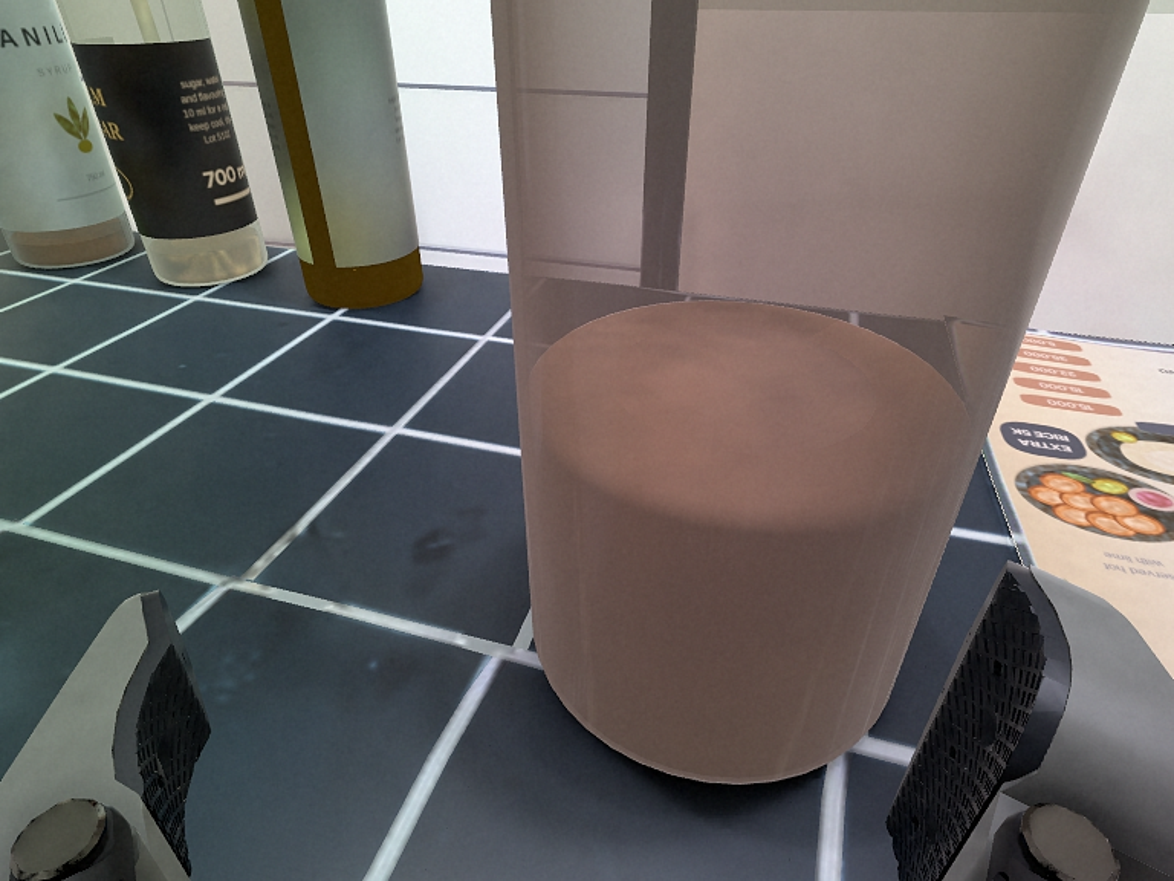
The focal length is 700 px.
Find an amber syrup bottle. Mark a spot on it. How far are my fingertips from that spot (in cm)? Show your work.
Where the fingertips would meet: pixel (571, 558), depth ≈ 12.8 cm
Amber syrup bottle: pixel (334, 112), depth ≈ 36.5 cm
Forward = object depth - fingertip depth = 36.5 - 12.8 = 23.7 cm
Right of the fingertips ≈ -12.8 cm
Down from the fingertips ≈ -19.1 cm
Distance = √(forward² + right² + down²) = √(23.7² + (-12.8)² + (-19.1)²) = 33.0 cm
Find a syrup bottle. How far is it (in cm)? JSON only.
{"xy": [164, 178], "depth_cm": 41.7}
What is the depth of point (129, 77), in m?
0.387
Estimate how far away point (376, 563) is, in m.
0.245
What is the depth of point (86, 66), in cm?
38.9
